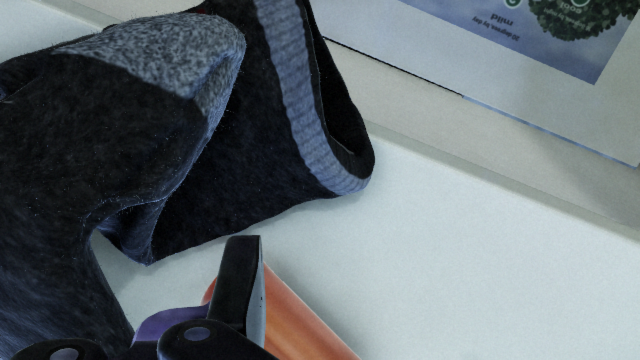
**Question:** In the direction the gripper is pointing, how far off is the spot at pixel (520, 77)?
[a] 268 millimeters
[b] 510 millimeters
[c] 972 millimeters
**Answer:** a

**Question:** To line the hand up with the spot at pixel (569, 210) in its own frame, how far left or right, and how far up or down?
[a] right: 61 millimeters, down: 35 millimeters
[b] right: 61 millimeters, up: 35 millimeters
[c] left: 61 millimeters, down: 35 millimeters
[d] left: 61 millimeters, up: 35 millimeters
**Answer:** a

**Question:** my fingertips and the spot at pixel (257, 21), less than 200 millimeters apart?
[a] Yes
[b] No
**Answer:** a

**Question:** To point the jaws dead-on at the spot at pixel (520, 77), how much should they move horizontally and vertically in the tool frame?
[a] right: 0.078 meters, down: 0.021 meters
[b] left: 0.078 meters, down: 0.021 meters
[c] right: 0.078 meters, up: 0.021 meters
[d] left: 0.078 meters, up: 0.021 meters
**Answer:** a

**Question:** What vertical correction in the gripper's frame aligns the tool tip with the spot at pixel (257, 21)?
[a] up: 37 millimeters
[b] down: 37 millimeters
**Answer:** a

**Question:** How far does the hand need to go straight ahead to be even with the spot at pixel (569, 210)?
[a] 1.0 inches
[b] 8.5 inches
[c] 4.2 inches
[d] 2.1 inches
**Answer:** c

